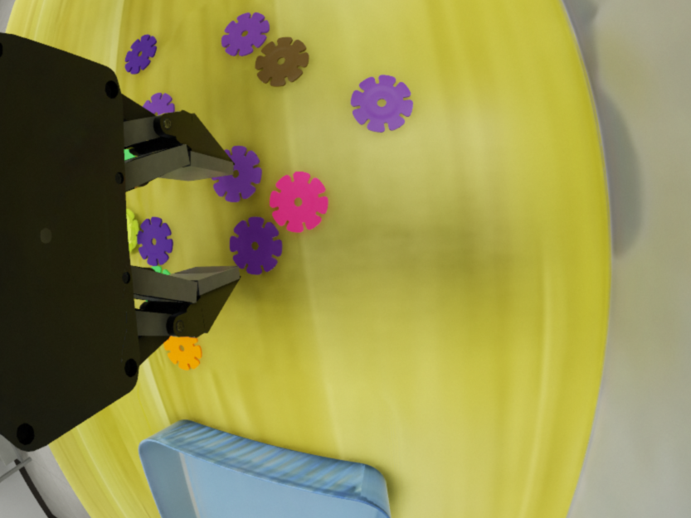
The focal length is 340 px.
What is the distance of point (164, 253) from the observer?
0.196 metres

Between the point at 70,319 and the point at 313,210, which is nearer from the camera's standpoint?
the point at 70,319

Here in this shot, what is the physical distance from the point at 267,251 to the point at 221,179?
5.1 centimetres

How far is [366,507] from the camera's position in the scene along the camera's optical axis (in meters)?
0.197

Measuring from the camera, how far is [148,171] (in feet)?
0.307

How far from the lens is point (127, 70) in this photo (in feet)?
0.609

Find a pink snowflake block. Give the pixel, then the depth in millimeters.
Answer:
[309, 215], 176 millimeters

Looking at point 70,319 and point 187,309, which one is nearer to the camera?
point 70,319

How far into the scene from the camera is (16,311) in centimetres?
3.9

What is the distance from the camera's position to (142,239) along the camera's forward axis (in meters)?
0.198

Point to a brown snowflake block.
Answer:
(283, 45)

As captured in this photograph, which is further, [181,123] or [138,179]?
[181,123]

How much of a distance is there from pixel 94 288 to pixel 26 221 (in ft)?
0.074

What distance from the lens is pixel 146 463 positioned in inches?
7.32

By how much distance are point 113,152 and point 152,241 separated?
0.153 meters

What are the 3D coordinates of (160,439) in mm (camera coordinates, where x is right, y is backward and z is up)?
(-123, -177, -118)

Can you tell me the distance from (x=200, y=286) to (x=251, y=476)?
12.2cm

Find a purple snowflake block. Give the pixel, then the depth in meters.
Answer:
[388,110], 0.162 meters

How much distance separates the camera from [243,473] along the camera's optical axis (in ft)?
0.537

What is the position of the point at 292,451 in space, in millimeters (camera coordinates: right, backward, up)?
(-36, -199, -129)
